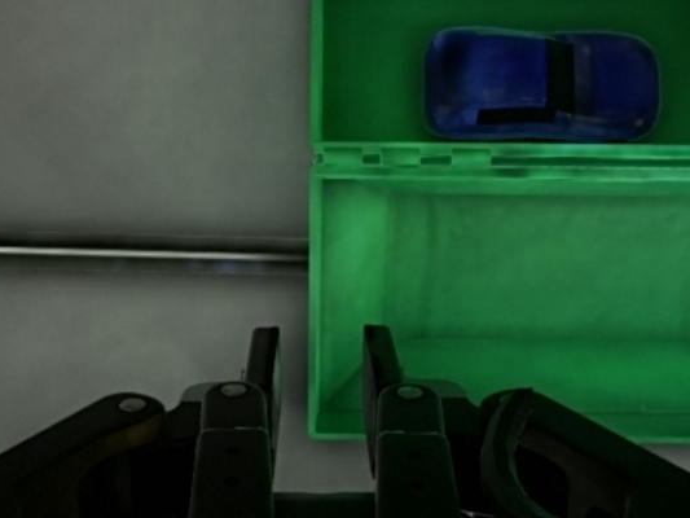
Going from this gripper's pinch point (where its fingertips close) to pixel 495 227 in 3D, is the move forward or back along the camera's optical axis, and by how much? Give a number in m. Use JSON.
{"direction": "forward", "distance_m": 0.022}

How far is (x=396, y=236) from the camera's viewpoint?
0.779 feet

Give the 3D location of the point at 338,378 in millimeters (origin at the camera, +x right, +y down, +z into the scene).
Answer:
(-2, 33, 242)

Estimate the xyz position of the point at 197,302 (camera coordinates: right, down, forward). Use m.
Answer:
(-0.043, 0.012, 0.255)

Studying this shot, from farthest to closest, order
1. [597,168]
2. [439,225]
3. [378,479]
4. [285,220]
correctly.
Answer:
[285,220]
[439,225]
[597,168]
[378,479]

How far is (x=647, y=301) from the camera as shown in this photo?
247 mm

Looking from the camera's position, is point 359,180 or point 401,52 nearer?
point 359,180

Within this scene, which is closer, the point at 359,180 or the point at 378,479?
the point at 378,479

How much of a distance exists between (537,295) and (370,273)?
1.85 inches

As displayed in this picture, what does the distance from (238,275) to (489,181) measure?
3.09 inches

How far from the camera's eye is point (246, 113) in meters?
0.269

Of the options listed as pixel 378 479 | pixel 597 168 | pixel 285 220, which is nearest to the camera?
pixel 378 479

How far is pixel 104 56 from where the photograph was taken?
0.272m

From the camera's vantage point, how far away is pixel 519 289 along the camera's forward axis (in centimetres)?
24.5

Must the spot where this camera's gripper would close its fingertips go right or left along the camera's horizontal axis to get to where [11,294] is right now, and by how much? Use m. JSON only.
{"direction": "left", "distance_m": 0.091}

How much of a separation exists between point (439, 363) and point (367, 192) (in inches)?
2.14

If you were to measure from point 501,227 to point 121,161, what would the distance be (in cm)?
11.4

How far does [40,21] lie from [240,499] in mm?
201

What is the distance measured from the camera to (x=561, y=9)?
0.271 meters

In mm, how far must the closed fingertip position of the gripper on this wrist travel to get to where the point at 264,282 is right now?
49

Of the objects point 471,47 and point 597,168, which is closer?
point 597,168

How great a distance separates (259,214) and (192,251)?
0.083 feet

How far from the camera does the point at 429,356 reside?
248 millimetres

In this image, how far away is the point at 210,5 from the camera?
27.8 cm

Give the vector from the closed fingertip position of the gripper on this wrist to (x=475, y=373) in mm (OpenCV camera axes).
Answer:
(42, 6, 31)

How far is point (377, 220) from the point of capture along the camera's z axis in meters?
0.232

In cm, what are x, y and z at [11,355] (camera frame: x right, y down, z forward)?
(-9.5, 2.7, 25.0)
